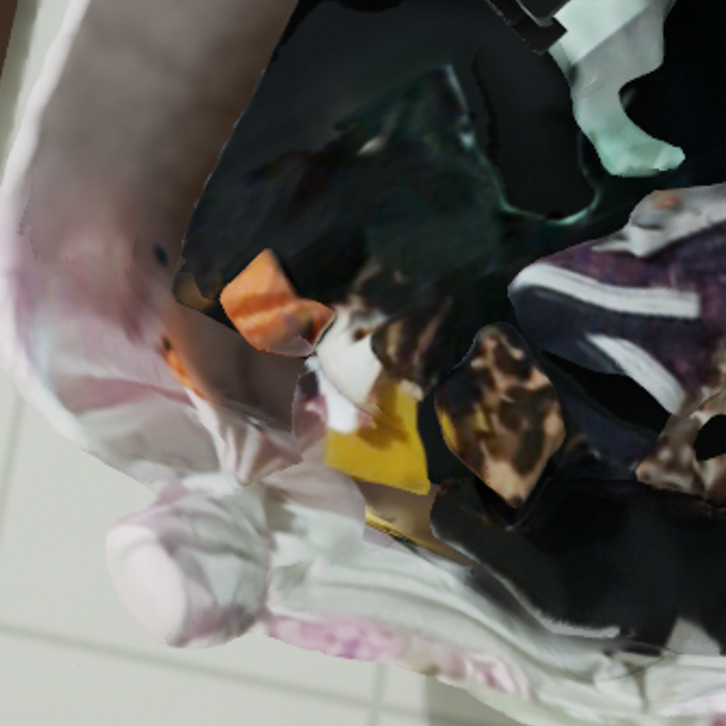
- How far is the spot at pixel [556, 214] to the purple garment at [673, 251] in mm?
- 84mm
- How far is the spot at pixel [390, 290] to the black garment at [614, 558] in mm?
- 251mm
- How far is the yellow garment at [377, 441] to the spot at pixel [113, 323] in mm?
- 195mm
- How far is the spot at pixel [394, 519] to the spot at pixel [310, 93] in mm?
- 351mm
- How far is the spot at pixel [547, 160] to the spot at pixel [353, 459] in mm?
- 241mm
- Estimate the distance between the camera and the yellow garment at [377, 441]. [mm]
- 1118mm
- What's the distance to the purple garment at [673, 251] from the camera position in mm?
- 1059mm
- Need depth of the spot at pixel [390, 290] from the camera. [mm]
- 1089mm
